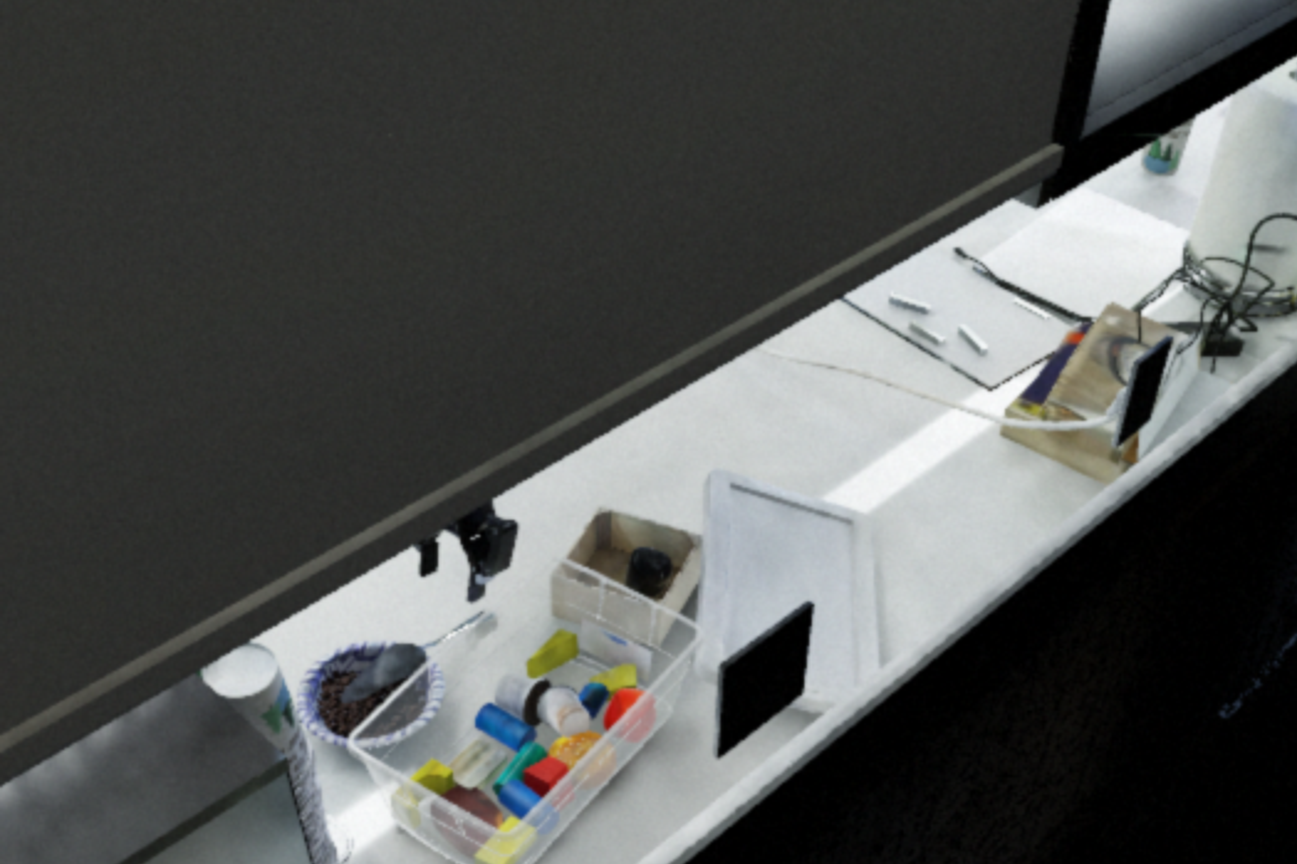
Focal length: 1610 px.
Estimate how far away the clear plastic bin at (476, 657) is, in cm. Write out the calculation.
True size ≈ 33.7 cm
Edge pixels: (410, 832), (633, 591)
Size in pixels = √((633 - 410)² + (832 - 591)²) = 328 px
Distance from the camera = focal length × true size / size in pixels = 1610 × 33.7 / 328 = 165.4 cm
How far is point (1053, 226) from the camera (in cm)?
248.3
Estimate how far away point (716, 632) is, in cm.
171.6
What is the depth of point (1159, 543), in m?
2.018
